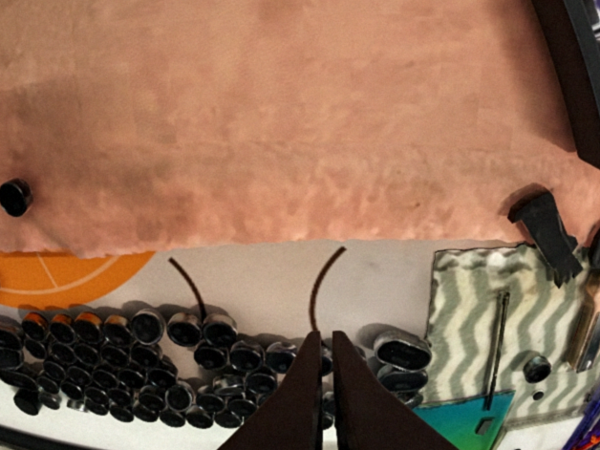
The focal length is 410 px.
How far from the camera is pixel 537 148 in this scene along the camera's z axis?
5.67 inches

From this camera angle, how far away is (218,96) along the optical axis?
0.140 m

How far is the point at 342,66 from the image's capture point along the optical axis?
0.440ft

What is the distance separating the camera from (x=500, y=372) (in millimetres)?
201

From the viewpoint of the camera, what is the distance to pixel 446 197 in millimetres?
155

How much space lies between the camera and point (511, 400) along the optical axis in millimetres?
210

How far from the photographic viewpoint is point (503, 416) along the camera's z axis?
0.216 m

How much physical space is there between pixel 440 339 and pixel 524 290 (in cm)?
4.8

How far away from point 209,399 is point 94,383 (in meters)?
0.071

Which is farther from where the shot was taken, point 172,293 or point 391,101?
point 172,293

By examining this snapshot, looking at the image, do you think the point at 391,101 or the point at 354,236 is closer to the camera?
the point at 391,101

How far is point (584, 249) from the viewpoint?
16.5 cm

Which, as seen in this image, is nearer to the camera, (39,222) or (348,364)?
(348,364)

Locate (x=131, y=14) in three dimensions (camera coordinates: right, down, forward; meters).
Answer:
(-0.060, -0.075, 0.125)

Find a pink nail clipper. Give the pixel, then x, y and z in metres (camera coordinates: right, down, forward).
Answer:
(597,315), at (0.154, 0.045, 0.170)

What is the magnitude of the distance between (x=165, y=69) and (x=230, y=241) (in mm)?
73

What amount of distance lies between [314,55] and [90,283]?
14.5 cm

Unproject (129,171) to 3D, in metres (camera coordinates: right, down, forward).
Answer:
(-0.067, -0.022, 0.152)
